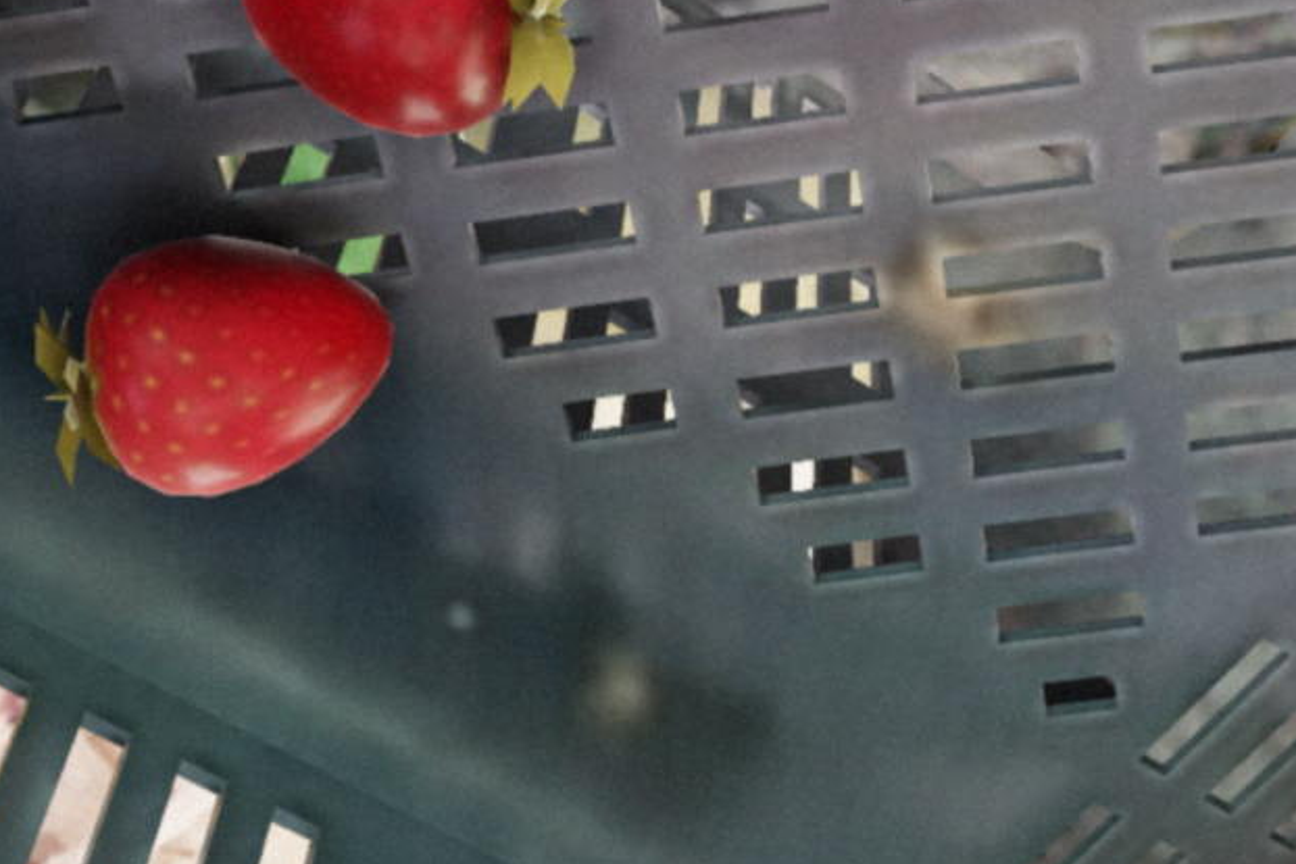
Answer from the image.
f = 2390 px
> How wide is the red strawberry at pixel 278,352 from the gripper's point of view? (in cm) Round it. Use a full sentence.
Side to side, the width of the red strawberry at pixel 278,352 is about 4 cm.
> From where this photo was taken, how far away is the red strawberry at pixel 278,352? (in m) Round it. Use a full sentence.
The range from the camera to the red strawberry at pixel 278,352 is 0.28 m.
